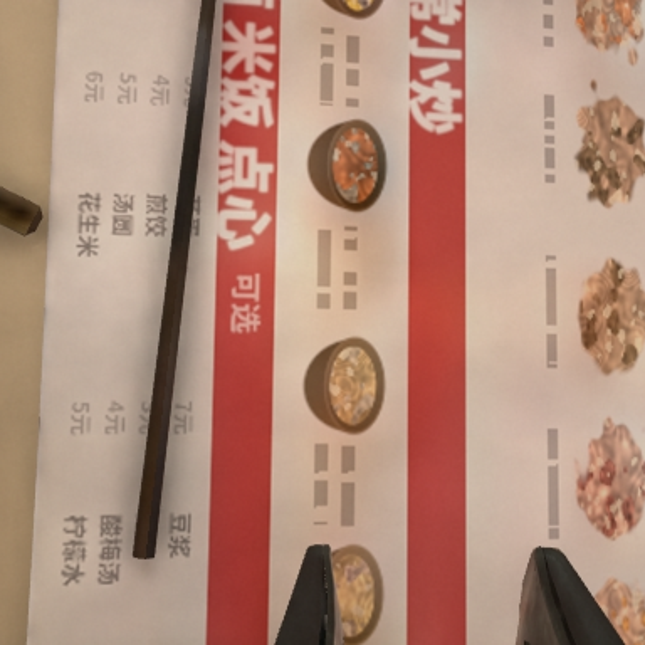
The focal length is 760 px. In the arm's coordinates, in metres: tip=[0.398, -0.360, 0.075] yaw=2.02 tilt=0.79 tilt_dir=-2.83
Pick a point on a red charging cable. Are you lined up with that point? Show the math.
Red charging cable: pixel (14, 217)
Where the gripper would land if lowered vertically: (328, 477)
Error right in the picture: about -0.094 m
Error up in the picture: about 0.077 m
Picture right, in the arm's axes = (cos(yaw), sin(yaw)) = (cos(2.02), sin(2.02)) = (-0.434, 0.901)
Picture up, in the arm's axes = (-sin(yaw), cos(yaw)) = (-0.901, -0.434)
Move = error right * picture right + error up * picture up = -0.094 * (-0.434, 0.901) + 0.077 * (-0.901, -0.434) = (-0.029, -0.118) m
Goal = tip + move = (0.398, -0.360) + (-0.029, -0.118) = (0.369, -0.478) m
Distance to move = sqrt((-0.029)^2 + (-0.118)^2) = 0.122 m
Lined up (within 0.02 m)? 0.122 >= 0.02, so no
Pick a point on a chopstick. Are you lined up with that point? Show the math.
Chopstick: pixel (157, 439)
Where the gripper would land if lowered vertically: (328, 477)
Error right in the picture: about -0.051 m
Error up in the picture: about 0.012 m
Picture right, in the arm's axes = (cos(yaw), sin(yaw)) = (cos(2.02), sin(2.02)) = (-0.434, 0.901)
Picture up, in the arm's axes = (-sin(yaw), cos(yaw)) = (-0.901, -0.434)
Move = error right * picture right + error up * picture up = -0.051 * (-0.434, 0.901) + 0.012 * (-0.901, -0.434) = (0.011, -0.051) m
Goal = tip + move = (0.398, -0.360) + (0.011, -0.051) = (0.409, -0.411) m
Distance to move = sqrt(0.011^2 + (-0.051)^2) = 0.052 m
Lined up (within 0.02 m)? 0.052 >= 0.02, so no
